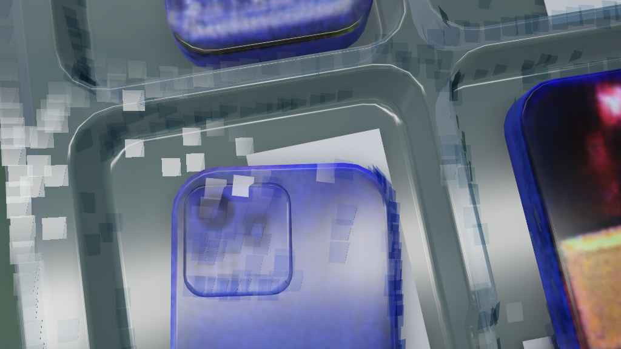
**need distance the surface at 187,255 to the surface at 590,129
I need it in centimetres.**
About 10.2 centimeters, straight-line.

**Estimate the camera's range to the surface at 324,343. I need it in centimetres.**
Close to 11.8 centimeters.

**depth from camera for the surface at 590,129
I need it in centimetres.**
Maybe 13.1 centimeters.

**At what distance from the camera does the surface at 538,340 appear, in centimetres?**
The camera is 13.5 centimeters from the surface at 538,340.

